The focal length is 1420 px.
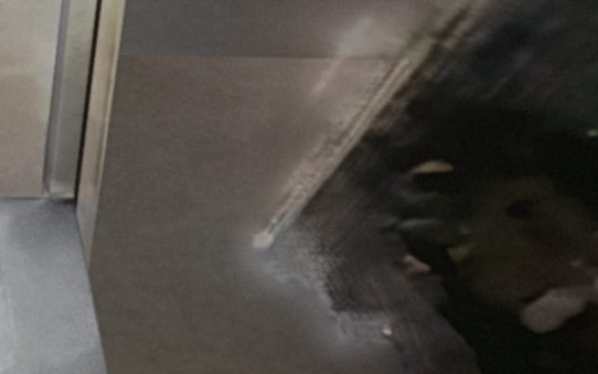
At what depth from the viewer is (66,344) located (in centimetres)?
152.8

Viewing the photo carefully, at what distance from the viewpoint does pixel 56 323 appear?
5.087 feet

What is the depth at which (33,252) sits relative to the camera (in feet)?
5.37

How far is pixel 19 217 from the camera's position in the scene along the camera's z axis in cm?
167.8

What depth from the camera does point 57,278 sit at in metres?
1.61

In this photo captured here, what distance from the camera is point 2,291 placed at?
157.3 centimetres
